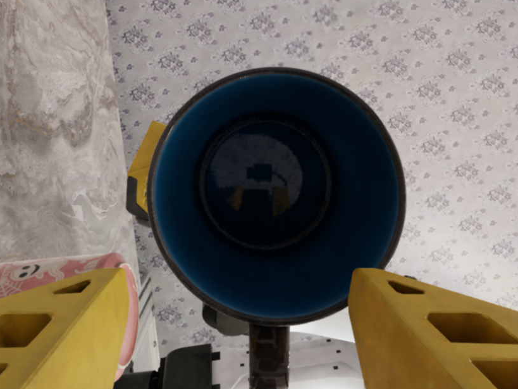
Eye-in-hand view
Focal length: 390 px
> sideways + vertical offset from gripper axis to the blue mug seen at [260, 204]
right by 13 mm, then down by 51 mm
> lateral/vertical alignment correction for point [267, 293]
right by 12 mm, then down by 51 mm
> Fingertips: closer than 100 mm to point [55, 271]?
no
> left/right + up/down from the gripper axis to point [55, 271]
left by 123 mm, then down by 123 mm
